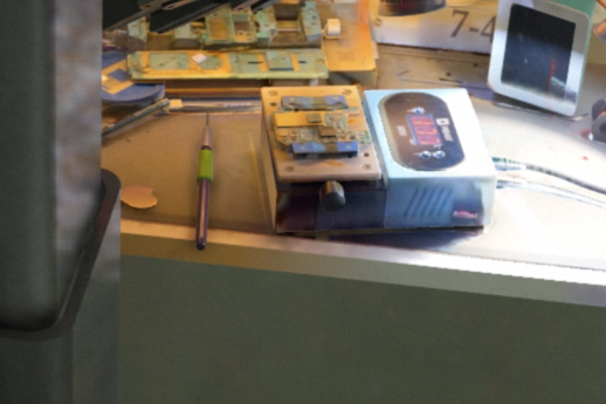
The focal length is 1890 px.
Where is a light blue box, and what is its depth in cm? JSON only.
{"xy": [412, 143], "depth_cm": 133.5}
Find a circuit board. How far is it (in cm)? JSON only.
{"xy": [283, 121], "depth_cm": 133.2}
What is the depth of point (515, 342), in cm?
202.7
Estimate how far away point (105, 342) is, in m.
0.97
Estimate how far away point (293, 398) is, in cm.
208.9
